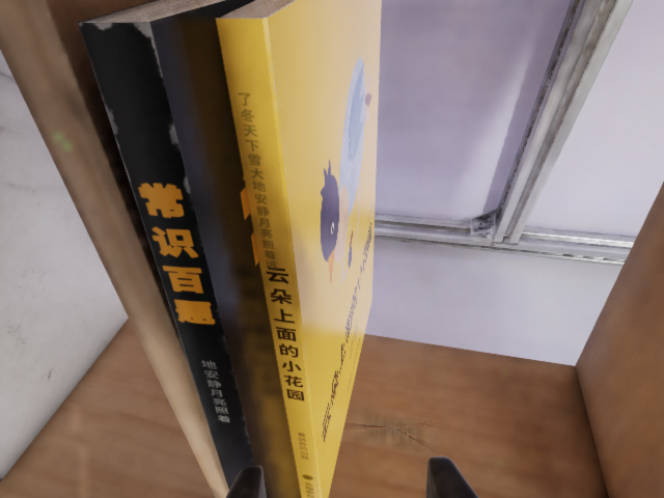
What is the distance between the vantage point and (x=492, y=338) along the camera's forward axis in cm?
52.8

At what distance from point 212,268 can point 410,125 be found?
407 millimetres

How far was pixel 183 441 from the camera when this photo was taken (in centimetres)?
33.0

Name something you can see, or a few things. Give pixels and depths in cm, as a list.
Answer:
- yellow book [331,90]: 12.7 cm
- black book [178,162]: 7.3 cm

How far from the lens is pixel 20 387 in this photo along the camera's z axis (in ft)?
1.051

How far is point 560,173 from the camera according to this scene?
475 millimetres

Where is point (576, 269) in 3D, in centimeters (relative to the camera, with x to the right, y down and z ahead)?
(31.3, 2.6, 56.1)

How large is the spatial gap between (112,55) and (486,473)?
0.332m

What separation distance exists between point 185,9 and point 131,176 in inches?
1.15

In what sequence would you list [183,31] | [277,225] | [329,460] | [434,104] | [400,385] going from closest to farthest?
1. [183,31]
2. [277,225]
3. [329,460]
4. [400,385]
5. [434,104]

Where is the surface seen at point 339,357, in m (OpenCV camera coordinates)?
(0.003, 0.049, 0.197)

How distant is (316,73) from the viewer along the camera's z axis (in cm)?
11.0

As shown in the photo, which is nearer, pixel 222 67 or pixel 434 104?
pixel 222 67

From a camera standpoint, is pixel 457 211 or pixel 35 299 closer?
pixel 35 299

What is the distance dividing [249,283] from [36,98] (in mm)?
57

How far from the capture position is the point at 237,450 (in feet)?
0.406

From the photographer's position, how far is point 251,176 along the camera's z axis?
0.316ft

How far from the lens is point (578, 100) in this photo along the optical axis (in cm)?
35.6
